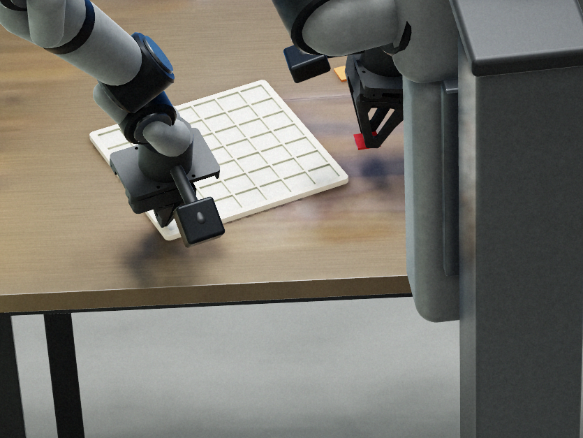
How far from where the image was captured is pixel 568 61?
8.273 ft

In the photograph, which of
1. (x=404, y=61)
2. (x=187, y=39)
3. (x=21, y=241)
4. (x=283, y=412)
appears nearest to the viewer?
(x=404, y=61)

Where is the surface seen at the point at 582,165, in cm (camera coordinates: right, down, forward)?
(26.0, -4.7, 259.7)

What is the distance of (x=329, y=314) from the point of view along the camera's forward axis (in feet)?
13.687

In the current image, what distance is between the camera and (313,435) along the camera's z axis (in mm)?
3968

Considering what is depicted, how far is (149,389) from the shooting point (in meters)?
4.057

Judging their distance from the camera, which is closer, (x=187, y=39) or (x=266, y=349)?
(x=187, y=39)

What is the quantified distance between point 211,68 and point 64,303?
43.1 cm

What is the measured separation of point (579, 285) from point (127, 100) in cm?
51.0

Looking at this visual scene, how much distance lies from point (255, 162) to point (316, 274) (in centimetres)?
20.7

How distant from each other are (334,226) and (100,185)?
271 mm

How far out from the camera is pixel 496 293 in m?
2.673

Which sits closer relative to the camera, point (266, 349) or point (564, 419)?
point (564, 419)

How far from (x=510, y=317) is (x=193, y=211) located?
0.435 meters

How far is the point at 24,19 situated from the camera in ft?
8.830

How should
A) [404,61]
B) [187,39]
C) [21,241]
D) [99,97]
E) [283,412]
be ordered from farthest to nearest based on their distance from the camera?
[283,412] > [187,39] > [21,241] > [99,97] > [404,61]

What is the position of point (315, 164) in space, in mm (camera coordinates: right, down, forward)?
(27, -60, 3206)

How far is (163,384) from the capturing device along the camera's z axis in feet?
13.334

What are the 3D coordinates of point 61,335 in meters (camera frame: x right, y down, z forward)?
(-0.299, 0.152, 3.788)

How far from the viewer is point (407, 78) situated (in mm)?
2709

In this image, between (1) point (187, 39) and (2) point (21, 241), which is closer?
(2) point (21, 241)

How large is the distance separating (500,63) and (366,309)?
168.7cm

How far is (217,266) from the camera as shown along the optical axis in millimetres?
3076
